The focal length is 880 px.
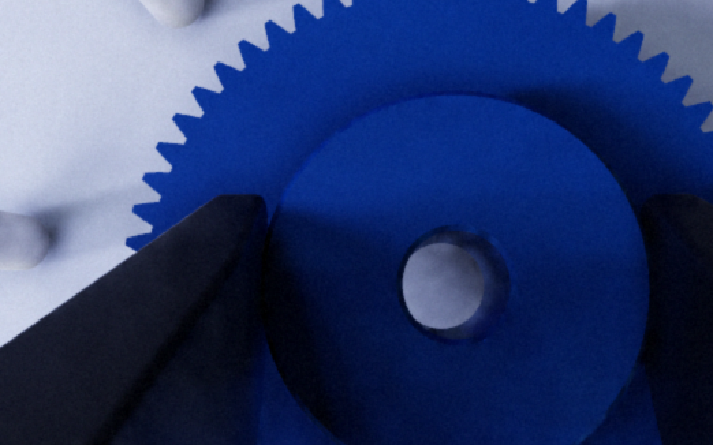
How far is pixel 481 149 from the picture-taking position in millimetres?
74

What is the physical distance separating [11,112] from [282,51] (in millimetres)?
55

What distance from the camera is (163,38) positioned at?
0.12 meters

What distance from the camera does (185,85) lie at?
123 mm

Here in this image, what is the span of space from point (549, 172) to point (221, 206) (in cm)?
2.8

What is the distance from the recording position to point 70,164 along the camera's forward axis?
0.402 ft

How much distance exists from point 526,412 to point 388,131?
0.03 meters

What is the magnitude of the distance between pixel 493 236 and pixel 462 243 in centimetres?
1.5

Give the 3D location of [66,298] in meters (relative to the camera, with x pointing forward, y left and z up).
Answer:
(0.121, 0.040, -0.010)

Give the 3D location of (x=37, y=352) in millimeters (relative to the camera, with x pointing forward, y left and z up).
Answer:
(50, 18, -7)

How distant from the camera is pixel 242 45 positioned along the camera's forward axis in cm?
8.6

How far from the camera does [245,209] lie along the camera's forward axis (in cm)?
7.2

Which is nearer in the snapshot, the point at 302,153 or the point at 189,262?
the point at 189,262

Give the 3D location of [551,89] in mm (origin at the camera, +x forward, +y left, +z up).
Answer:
(85, -19, 13)

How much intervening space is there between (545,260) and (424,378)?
0.047 ft

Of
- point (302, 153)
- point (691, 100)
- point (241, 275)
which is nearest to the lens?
point (241, 275)

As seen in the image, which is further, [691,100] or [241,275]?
[691,100]

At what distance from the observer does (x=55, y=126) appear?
0.12m

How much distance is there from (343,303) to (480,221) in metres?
0.01

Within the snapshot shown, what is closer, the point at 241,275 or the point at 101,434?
the point at 101,434

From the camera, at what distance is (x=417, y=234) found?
7.4 cm

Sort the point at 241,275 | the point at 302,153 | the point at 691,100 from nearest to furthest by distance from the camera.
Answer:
the point at 241,275, the point at 302,153, the point at 691,100

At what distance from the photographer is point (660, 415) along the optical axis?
7.1cm
